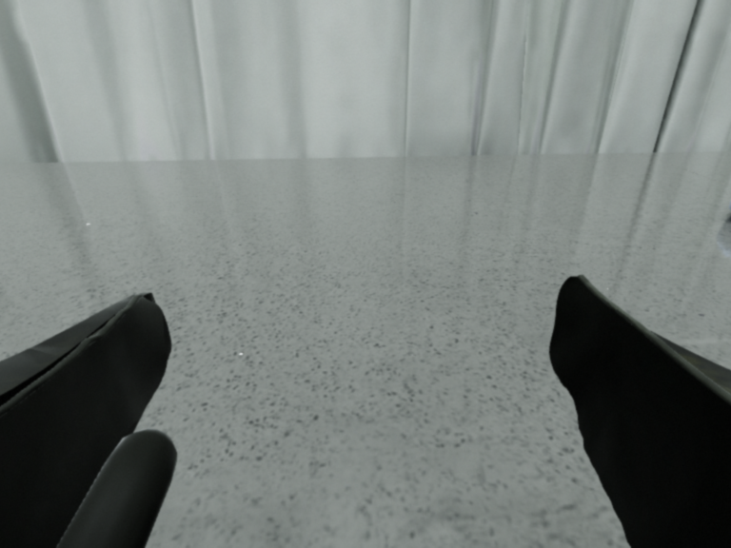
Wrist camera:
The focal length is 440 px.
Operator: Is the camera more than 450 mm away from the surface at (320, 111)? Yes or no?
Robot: Yes.
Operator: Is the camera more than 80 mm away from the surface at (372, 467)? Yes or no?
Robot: Yes.
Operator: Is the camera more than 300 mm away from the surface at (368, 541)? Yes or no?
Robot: No.
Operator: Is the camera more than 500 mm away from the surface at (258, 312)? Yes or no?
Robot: No.
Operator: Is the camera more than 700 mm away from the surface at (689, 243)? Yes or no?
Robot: No.
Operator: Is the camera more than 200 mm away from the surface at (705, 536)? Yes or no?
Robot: No.
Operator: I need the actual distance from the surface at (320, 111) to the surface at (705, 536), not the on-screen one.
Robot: 684 mm.
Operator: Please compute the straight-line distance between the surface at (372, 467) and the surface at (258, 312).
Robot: 144 mm.
